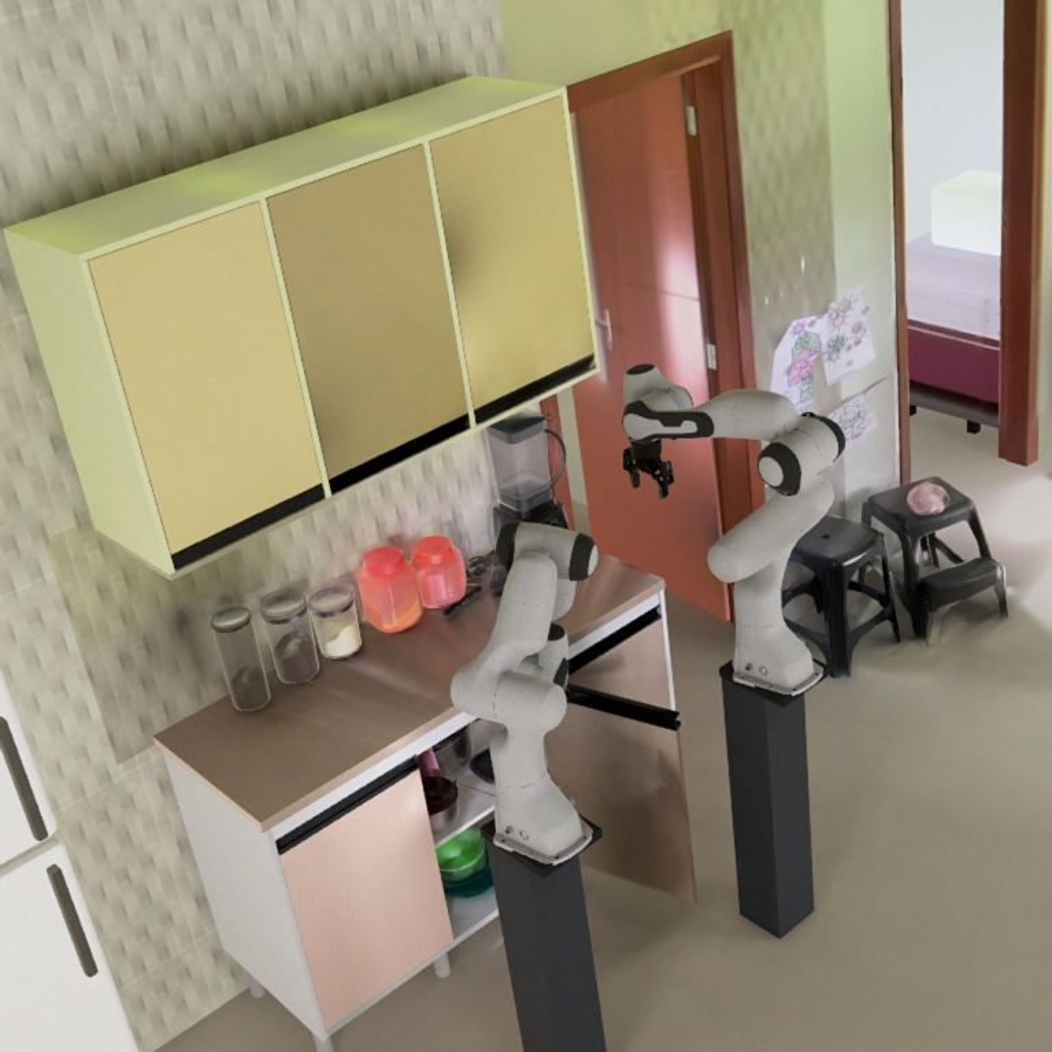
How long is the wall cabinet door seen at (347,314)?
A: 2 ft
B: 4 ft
A
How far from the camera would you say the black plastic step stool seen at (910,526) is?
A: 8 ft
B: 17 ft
B
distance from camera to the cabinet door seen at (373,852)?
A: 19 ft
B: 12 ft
B
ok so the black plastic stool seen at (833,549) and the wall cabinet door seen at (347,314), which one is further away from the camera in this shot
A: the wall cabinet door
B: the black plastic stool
B
